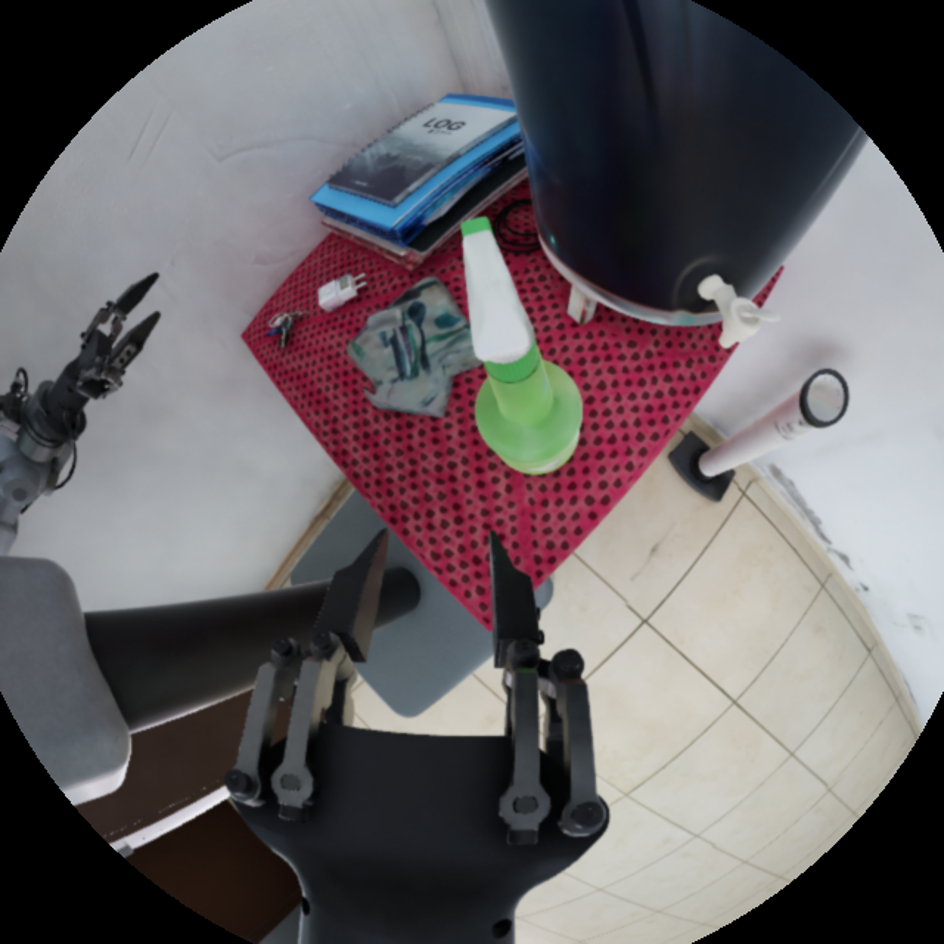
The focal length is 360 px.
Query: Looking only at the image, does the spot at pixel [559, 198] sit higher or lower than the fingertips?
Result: higher
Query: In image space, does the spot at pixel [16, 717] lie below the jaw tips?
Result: yep
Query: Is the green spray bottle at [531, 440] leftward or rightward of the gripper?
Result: right
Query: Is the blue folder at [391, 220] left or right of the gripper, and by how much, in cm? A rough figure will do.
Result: 8 cm to the left
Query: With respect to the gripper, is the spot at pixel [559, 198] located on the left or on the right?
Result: right
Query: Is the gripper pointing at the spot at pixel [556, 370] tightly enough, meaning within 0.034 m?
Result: nope
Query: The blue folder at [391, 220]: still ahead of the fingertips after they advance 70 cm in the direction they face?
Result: nope
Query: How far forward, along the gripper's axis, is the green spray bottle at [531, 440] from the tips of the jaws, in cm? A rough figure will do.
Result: 11 cm
